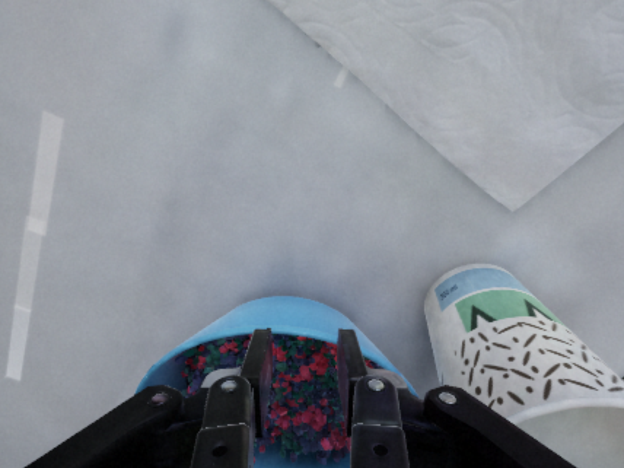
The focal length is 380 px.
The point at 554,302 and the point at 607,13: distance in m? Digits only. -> 0.166
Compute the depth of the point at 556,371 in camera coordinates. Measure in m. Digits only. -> 0.150
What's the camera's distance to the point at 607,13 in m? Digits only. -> 0.175
